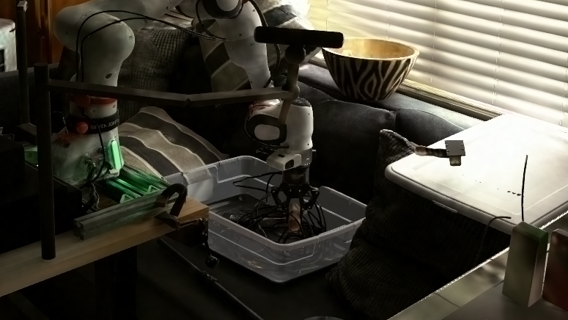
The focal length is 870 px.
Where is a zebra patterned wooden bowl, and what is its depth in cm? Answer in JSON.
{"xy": [379, 75], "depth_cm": 264.0}
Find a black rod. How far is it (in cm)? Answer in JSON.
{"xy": [204, 276], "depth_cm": 224.0}
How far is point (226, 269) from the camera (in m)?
2.348
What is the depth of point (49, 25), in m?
3.813
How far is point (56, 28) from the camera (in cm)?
208.5
